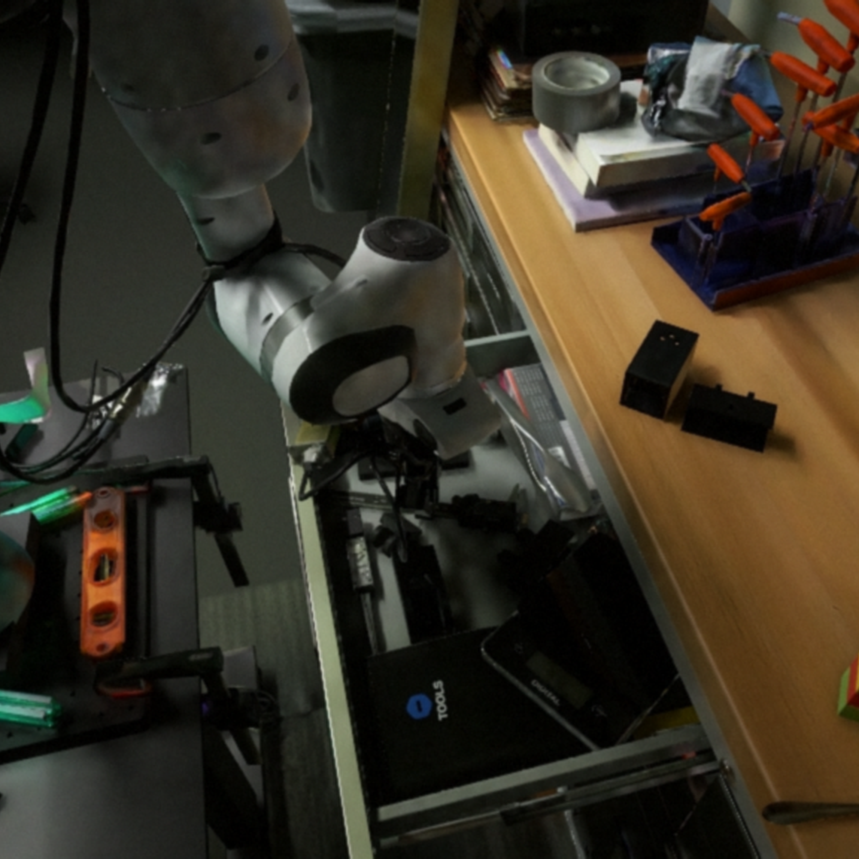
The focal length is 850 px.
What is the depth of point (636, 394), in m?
0.82
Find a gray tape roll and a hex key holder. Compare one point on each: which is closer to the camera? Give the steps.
Gray tape roll: pixel (567, 84), depth ≈ 105.1 cm
Hex key holder: pixel (786, 252), depth ≈ 93.1 cm
Comparison: 93.1 < 105.1
Closer to the camera: hex key holder
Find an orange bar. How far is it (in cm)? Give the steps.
Location: (97, 600)
Edge pixels: (82, 575), (126, 577)
Apparent size = √((126 − 82)² + (577 − 575)²) = 44 px
Actual size ≈ 4.2 cm
Distance from the camera = focal length × actual size ÷ apparent size = 850 × 4.2 ÷ 44 = 81.1 cm
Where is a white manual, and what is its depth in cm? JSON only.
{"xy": [649, 158], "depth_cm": 96.1}
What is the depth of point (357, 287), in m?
0.63
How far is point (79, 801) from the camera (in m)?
0.70
